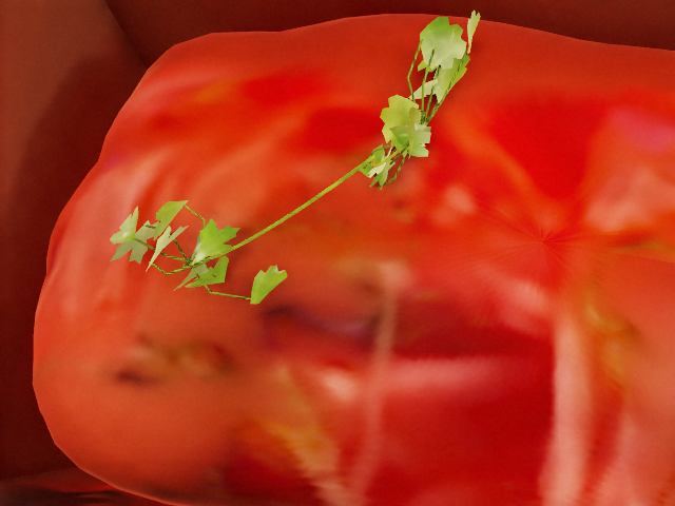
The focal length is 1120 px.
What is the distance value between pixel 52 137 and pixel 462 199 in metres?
0.24

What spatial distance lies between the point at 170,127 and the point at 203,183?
0.04 metres

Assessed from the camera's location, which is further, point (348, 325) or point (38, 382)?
point (38, 382)

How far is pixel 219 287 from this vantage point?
414 millimetres

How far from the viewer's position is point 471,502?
1.420 ft

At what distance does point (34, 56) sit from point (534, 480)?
288 millimetres

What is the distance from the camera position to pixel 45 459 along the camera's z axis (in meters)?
0.65

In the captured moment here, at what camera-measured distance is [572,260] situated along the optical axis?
1.312ft

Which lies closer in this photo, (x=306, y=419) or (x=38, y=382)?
(x=306, y=419)

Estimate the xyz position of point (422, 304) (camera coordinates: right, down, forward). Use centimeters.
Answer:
(3.1, 1.9, 40.6)

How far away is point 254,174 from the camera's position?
0.42 meters

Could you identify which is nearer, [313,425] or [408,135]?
[408,135]

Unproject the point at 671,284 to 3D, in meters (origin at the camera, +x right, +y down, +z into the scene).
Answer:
(0.120, 0.011, 0.403)

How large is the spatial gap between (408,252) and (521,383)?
2.48 inches

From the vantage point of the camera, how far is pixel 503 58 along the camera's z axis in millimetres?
438

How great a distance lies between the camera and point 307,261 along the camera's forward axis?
41.1 centimetres

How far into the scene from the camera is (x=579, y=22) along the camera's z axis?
532mm
